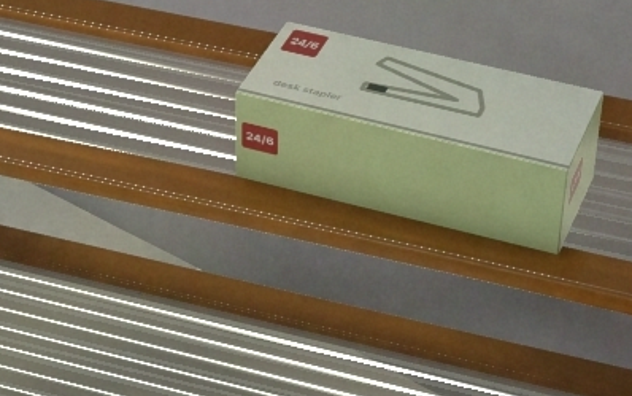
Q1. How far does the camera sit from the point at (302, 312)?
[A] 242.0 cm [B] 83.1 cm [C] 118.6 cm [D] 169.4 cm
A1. [B] 83.1 cm

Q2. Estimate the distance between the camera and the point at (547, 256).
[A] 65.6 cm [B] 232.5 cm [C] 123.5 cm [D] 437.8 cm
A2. [A] 65.6 cm

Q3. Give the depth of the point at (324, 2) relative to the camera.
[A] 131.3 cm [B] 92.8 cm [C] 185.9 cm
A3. [B] 92.8 cm

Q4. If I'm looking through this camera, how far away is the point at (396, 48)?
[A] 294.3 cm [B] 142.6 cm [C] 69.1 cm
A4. [C] 69.1 cm

